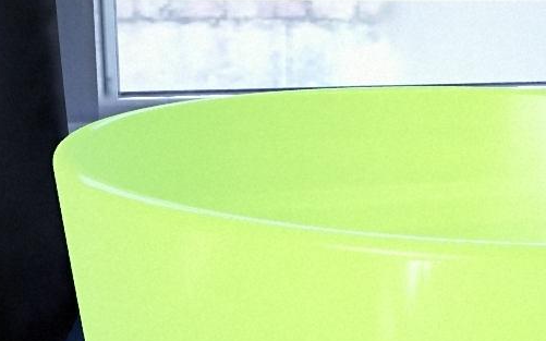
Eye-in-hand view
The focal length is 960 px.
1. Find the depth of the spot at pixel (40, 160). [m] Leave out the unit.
0.387
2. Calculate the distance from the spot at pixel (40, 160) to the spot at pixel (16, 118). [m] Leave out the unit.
0.019
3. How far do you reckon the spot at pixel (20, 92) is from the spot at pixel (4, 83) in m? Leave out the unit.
0.006
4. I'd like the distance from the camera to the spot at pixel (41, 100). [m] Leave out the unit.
0.387
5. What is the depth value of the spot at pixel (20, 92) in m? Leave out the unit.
0.384
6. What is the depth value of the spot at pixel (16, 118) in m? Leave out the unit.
0.383
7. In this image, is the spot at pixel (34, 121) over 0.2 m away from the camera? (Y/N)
Y
